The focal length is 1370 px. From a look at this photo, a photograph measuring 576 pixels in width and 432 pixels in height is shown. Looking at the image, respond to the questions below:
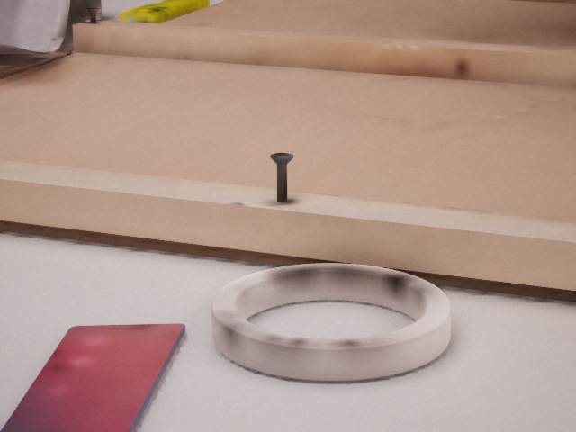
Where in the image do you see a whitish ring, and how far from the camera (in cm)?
[256, 298], 37.7 cm

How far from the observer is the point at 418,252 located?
1.297 feet

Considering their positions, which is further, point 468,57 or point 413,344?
point 468,57

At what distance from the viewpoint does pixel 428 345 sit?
34.3 cm

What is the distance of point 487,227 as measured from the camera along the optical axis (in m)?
0.391

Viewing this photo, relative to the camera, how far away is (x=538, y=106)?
0.605 meters

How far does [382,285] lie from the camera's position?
0.382 meters

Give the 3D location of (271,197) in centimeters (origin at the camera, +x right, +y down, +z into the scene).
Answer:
(-0.5, -0.6, 42.1)

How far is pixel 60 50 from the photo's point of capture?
758 millimetres

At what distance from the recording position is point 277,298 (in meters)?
0.383

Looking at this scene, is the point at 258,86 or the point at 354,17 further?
the point at 354,17

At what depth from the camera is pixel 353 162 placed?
51.5 centimetres

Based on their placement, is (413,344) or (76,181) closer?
(413,344)

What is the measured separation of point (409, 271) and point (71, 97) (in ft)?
0.896

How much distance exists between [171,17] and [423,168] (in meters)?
0.391

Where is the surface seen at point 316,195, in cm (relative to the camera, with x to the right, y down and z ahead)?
(0.9, -0.6, 42.2)

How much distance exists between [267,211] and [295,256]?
16 millimetres

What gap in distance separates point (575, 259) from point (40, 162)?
0.736ft
